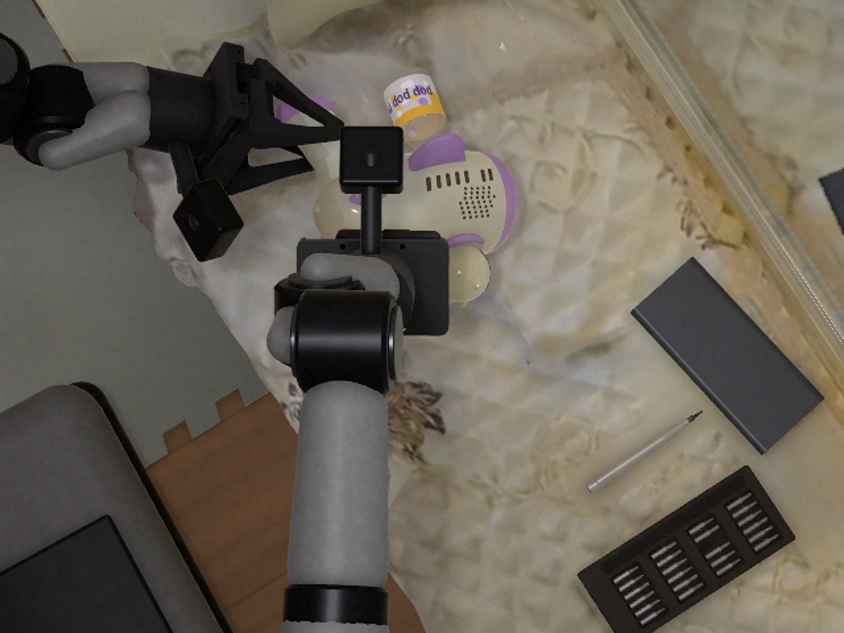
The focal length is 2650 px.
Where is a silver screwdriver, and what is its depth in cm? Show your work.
Position in the image: (608, 474)
Edges: (588, 489), (688, 420)
Apparent size = sqrt((688 - 588)**2 + (489 - 420)**2) = 121 px
True size ~ 8.9 cm
Distance from the camera = focal length * true size / apparent size = 2650 * 8.9 / 121 = 194.9 cm
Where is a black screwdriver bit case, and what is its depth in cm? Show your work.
Position in the image: (679, 521)
Edges: (600, 611), (772, 501)
Apparent size = sqrt((772 - 600)**2 + (611 - 501)**2) = 204 px
True size ~ 14.8 cm
Distance from the camera = focal length * true size / apparent size = 2650 * 14.8 / 204 = 192.3 cm
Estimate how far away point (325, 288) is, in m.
1.66
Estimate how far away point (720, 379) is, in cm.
192.4
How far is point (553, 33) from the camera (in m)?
1.98
